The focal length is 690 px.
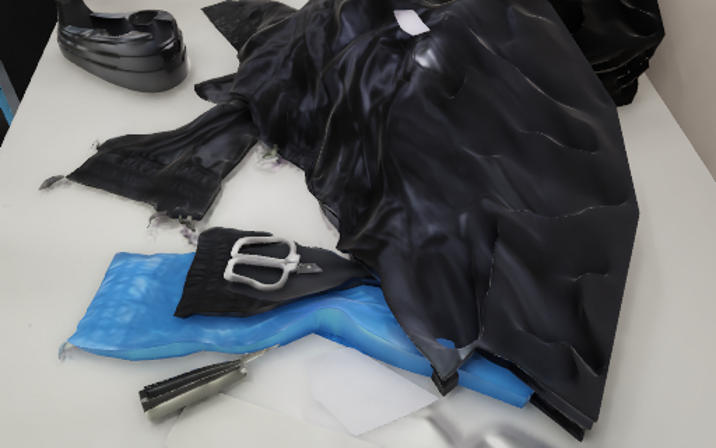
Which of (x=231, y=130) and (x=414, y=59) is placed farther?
(x=231, y=130)

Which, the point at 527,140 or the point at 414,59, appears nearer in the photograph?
the point at 527,140

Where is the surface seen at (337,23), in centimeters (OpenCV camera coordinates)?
(-2.1, -21.2, 72.3)

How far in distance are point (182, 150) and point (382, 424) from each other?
14.79 inches

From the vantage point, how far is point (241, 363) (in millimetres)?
530

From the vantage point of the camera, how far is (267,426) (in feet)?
1.682

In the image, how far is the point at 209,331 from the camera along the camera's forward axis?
22.10 inches

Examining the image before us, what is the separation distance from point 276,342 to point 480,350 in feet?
0.537

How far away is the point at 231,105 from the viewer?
76.5 cm

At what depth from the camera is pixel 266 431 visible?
50.9cm

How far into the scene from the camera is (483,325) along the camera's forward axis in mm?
530

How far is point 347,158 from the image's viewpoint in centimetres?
65.0

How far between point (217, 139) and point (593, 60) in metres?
0.401

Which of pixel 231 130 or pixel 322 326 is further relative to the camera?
pixel 231 130

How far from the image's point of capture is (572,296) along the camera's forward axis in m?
0.534

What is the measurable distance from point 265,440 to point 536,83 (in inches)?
15.86

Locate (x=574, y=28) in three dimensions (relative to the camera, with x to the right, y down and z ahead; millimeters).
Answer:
(230, -208, 730)
